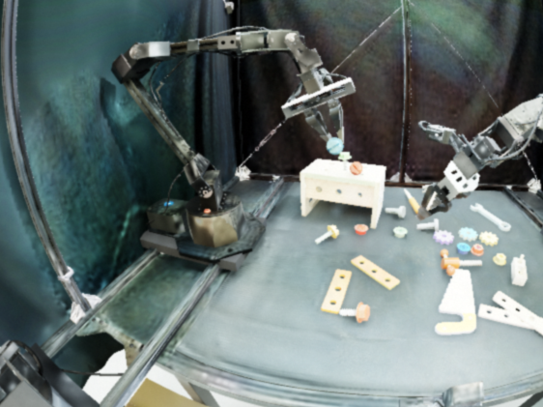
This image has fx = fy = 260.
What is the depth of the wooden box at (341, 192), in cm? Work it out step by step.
Real size ≈ 21.4 cm
Edges: (300, 188), (382, 197)
Size in the image = √((382 - 300)² + (197 - 188)²) = 82 px
Depth = focal length · real size / size in the image = 260 · 21.4 / 82 = 67.9 cm
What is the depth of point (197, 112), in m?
0.724
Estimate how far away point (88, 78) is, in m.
0.362
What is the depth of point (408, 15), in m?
0.670
